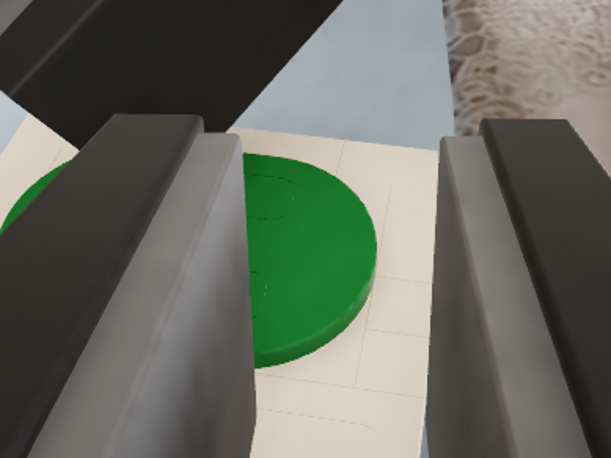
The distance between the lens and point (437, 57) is 15.4 centimeters.
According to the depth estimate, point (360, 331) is 9.8 centimeters from the camera.
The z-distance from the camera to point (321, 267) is 10.1 centimeters.
